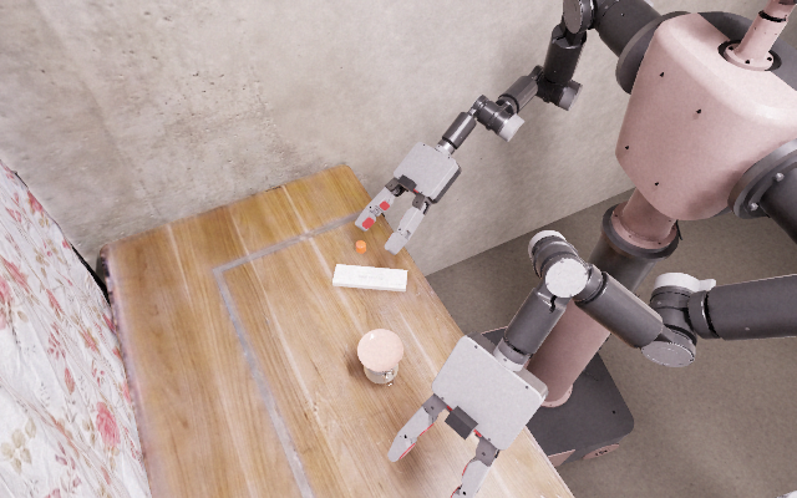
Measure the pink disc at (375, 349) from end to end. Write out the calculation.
True size ~ 9.9 cm
Edge pixels: (357, 349), (403, 349)
Size in the image = 403 - 357 = 46 px
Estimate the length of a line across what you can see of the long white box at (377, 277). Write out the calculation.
True size ~ 18.9 cm
Edge pixels: (333, 274), (405, 280)
Size in the image = sqrt((405 - 333)**2 + (280 - 274)**2) = 72 px
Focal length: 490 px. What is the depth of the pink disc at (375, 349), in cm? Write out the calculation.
Distance from the camera = focal length * true size / size in the image = 490 * 9.9 / 46 = 105.5 cm
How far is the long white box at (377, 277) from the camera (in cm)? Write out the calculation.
Distance from the camera = focal length * true size / size in the image = 490 * 18.9 / 72 = 128.6 cm
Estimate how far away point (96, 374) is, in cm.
96.7
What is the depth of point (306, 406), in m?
1.072
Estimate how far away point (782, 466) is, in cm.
183.0
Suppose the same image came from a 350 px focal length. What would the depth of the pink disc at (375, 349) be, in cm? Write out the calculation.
Distance from the camera = focal length * true size / size in the image = 350 * 9.9 / 46 = 75.3 cm
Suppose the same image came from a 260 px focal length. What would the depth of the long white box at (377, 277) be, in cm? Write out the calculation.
Distance from the camera = focal length * true size / size in the image = 260 * 18.9 / 72 = 68.2 cm
